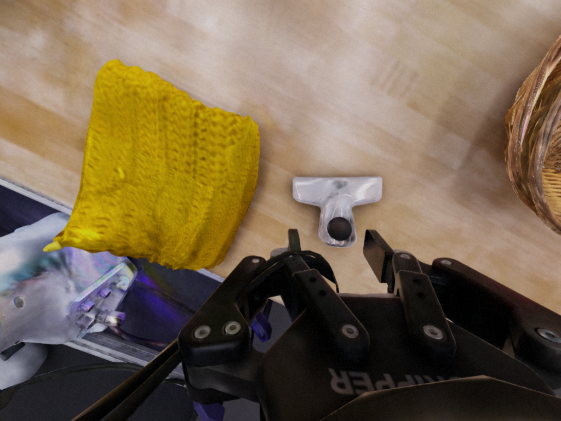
Say the depth of the clip at (369,189). Give it in centimeters.
20.8
What's the distance from my viewpoint to the yellow knitted cloth at (171,207) in centimeters?
19.1
How far is the yellow knitted cloth at (171,207) from the spot at (539,322) in centimeters?
22.3
Next: the brown wicker basket at (521,117) or the spot at (68,413), which is closer to the camera?
brown wicker basket at (521,117)
Depth difference? the spot at (194,100) vs. the spot at (539,322). Give it in centimeters.
9.4
Do you think the spot at (182,112) or the spot at (404,342) is closer to the camera?
spot at (404,342)
